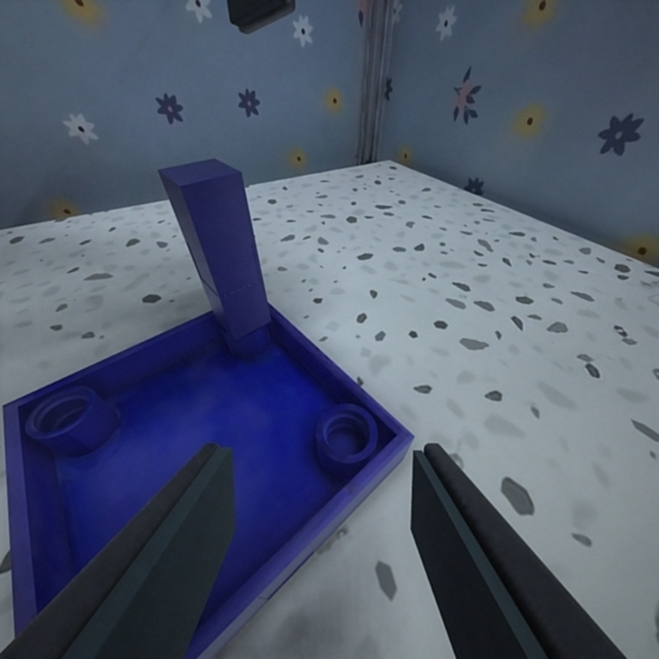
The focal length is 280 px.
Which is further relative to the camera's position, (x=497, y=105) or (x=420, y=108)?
(x=420, y=108)

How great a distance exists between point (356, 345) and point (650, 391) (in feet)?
0.696

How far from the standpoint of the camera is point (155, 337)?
0.198 metres

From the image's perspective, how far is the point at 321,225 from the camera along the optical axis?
0.387 m

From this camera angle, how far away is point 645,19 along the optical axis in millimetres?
281

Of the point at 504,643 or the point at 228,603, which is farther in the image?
the point at 228,603

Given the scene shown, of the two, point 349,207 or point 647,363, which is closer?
point 647,363

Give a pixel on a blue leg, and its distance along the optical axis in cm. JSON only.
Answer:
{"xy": [238, 287], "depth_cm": 17.4}

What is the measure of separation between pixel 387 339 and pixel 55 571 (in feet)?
0.734

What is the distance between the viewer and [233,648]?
11.8cm

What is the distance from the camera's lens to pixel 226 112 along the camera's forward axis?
498 millimetres

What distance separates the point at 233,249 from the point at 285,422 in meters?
0.109

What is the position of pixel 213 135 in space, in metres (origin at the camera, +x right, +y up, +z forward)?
(-0.206, 0.347, 0.508)

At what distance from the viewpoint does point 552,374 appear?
0.702 feet

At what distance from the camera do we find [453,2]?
1.372 feet

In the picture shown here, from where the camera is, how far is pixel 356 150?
2.126 ft

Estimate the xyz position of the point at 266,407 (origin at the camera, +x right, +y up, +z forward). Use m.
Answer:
(-0.041, -0.051, 0.188)

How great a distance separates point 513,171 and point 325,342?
1.337ft
